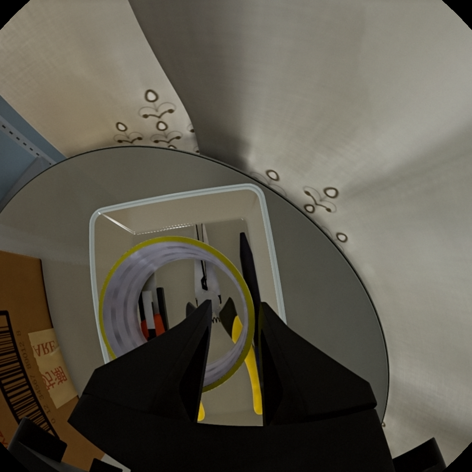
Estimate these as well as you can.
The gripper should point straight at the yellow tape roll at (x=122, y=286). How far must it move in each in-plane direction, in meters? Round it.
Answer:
0.07 metres to the left, then 0.01 metres up
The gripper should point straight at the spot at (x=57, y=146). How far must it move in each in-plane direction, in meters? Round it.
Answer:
0.20 metres to the left, then 0.11 metres up
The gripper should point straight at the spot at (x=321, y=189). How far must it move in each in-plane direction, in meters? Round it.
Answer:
0.06 metres to the right, then 0.06 metres up
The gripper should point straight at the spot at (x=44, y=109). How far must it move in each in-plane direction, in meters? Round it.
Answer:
0.17 metres to the left, then 0.14 metres up
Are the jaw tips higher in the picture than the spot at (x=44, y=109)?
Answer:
no
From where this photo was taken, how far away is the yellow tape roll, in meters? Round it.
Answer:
0.12 metres
